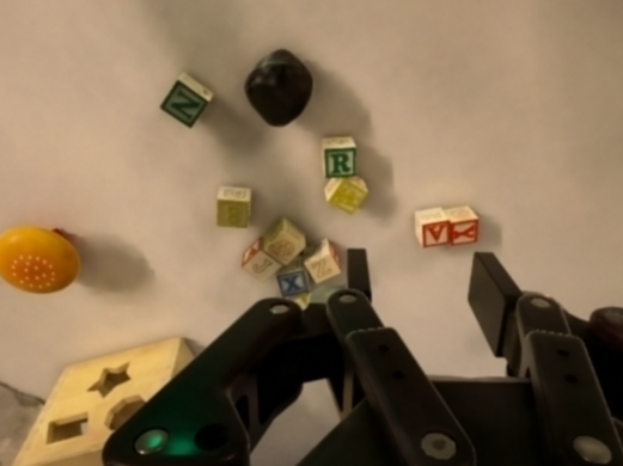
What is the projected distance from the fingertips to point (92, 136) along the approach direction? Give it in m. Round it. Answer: 0.26
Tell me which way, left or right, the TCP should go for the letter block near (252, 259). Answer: left
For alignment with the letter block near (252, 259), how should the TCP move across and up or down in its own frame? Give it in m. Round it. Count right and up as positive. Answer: [-0.12, -0.11]
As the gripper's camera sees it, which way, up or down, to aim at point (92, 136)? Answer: up
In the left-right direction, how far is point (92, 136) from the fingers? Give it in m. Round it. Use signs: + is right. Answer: -0.26
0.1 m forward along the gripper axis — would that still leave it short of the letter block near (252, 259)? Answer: Yes.
